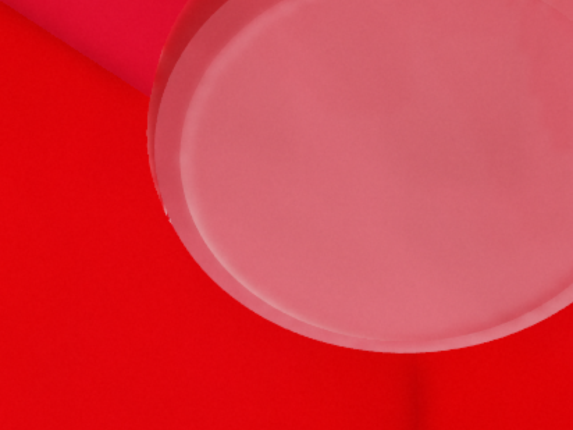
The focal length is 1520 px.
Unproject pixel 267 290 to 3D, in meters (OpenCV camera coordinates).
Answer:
(-0.001, 0.006, 0.123)

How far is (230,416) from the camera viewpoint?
17.4cm

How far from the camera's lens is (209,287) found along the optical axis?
0.186m

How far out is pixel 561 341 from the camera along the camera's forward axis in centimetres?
17.9

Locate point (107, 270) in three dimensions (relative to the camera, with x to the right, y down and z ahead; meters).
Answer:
(-0.021, 0.006, 0.176)

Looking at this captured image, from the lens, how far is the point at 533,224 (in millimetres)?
118

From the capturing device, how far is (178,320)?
17.9cm

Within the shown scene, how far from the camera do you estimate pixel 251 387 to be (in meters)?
0.180

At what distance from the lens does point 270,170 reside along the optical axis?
0.380ft

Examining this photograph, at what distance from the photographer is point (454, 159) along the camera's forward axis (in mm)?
115

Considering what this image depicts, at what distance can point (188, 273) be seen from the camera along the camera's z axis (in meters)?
0.185
